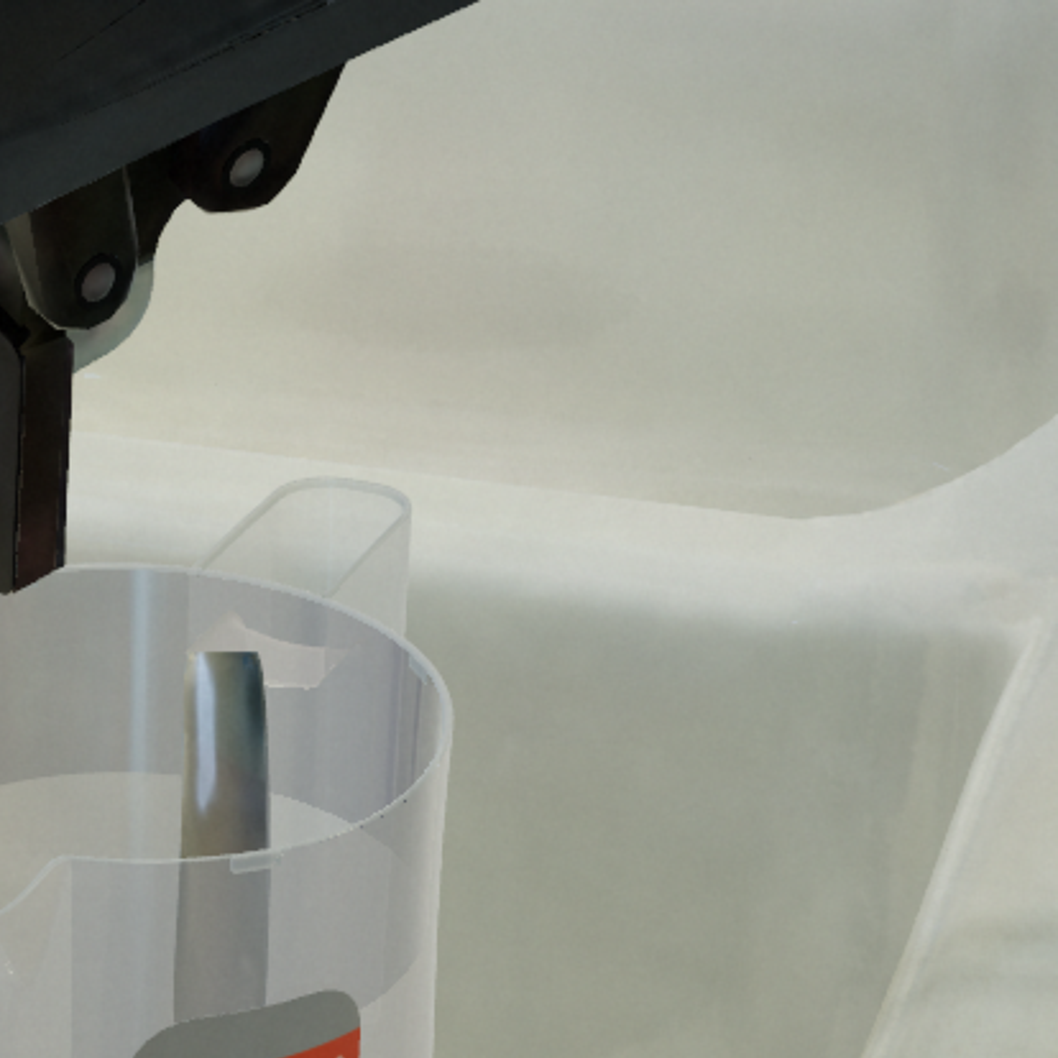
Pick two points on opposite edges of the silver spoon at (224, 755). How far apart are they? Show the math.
Physical span: about 1.8 cm
Edges: (182, 755), (268, 755)
Apparent span = 268 - 182 = 86 px
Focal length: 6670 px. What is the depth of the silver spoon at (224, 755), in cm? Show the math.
Distance from the camera = focal length * physical span / apparent span = 6670 * 1.8 / 86 = 139.6 cm
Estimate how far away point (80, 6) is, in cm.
48.8
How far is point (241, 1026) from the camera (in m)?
1.240
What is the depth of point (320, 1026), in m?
1.251
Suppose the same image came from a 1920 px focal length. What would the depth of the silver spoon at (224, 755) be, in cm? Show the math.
Distance from the camera = focal length * physical span / apparent span = 1920 * 1.8 / 86 = 40.2 cm
